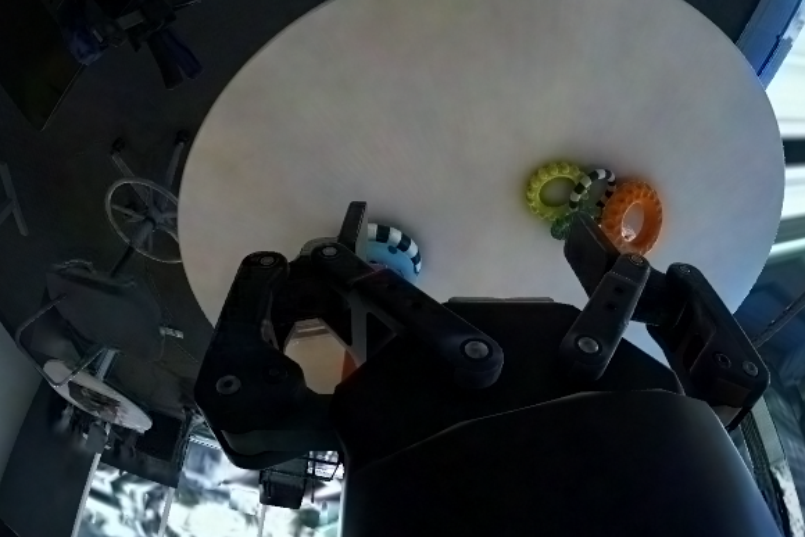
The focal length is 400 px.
How far away along the pointing direction is the orange ring at x=629, y=199 from the gripper fingertips?
0.173 meters
How far away along the pointing direction is the yellow green ring at x=554, y=169 from the gripper fingertips?
0.188 meters
How far away along the pointing direction is point x=634, y=101 from the gripper fingertips?
0.183 meters
How far away along the pointing direction is point x=543, y=121 from the gripper fingertips?
0.191 meters
How far away along the pointing direction is point x=662, y=118 from the gripper fingertips?
0.185 meters
does the gripper need to shift left to line up with the yellow green ring at x=554, y=169
no
